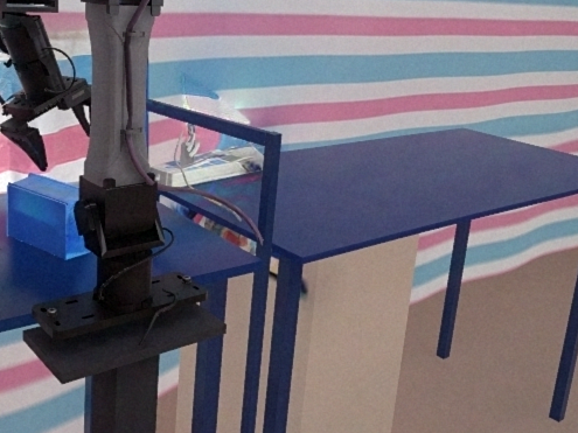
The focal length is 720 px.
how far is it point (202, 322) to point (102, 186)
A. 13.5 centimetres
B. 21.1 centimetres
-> B. 21.1 centimetres
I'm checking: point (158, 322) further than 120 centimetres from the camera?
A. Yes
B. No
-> B. No
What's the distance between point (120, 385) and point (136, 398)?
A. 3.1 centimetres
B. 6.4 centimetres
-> A. 3.1 centimetres
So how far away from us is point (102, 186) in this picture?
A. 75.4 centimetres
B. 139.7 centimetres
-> A. 75.4 centimetres
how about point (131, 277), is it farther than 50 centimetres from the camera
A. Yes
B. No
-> A. Yes
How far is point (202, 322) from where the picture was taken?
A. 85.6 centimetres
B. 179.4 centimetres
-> A. 85.6 centimetres
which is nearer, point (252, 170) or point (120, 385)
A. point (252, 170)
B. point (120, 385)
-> B. point (120, 385)
